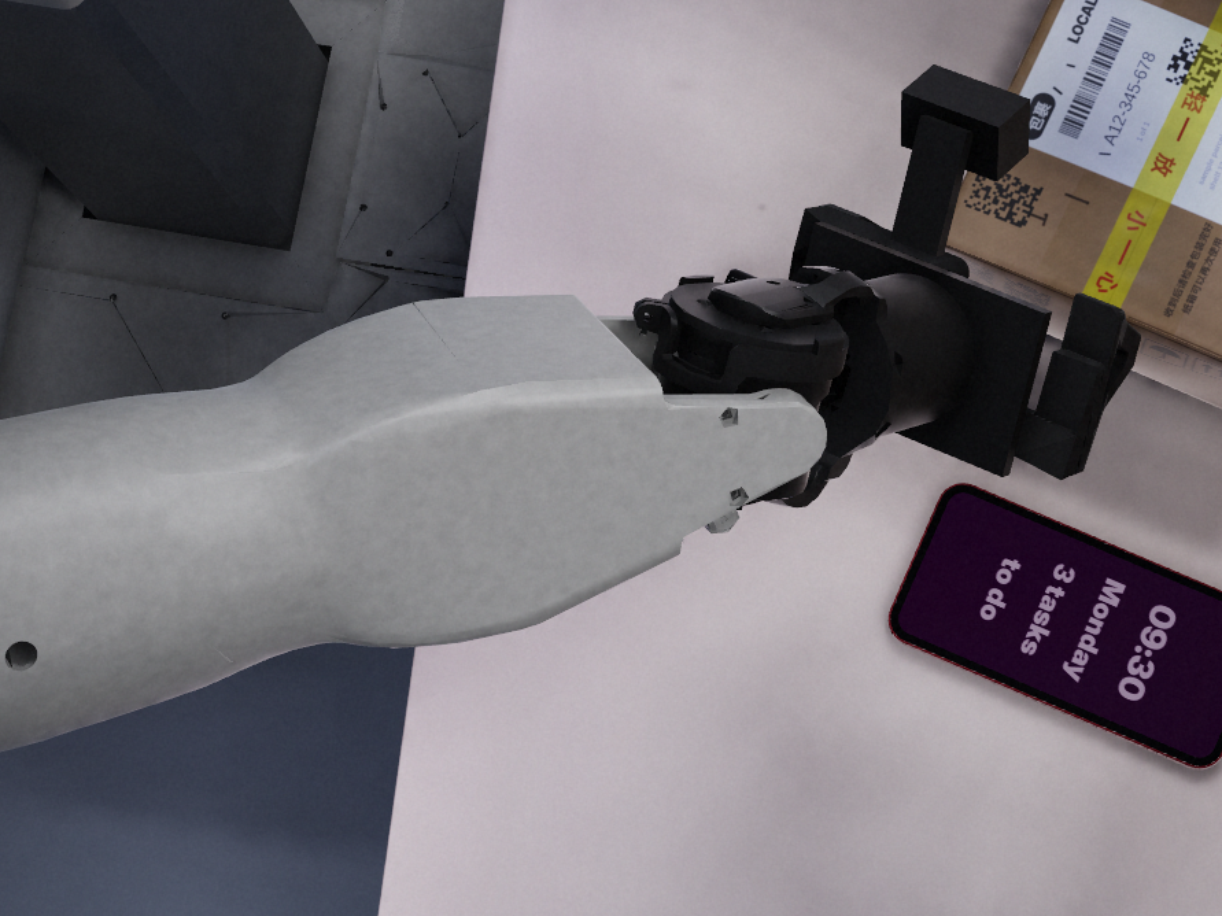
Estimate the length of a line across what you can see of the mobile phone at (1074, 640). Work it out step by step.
True span ≈ 7.6 cm
Edge pixels: (1046, 706), (1115, 545)
Span in pixels = √((1115 − 1046)² + (706 − 545)²) = 175 px
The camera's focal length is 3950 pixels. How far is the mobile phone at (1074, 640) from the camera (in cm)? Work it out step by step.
Depth = focal length × true span ÷ span in pixels = 3950 × 7.6 ÷ 175 = 171.5 cm
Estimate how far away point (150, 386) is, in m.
2.23
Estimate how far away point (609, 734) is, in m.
1.72
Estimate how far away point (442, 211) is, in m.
2.24
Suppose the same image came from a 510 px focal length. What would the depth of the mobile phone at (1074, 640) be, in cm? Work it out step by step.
Depth = focal length × true span ÷ span in pixels = 510 × 7.6 ÷ 175 = 22.1 cm
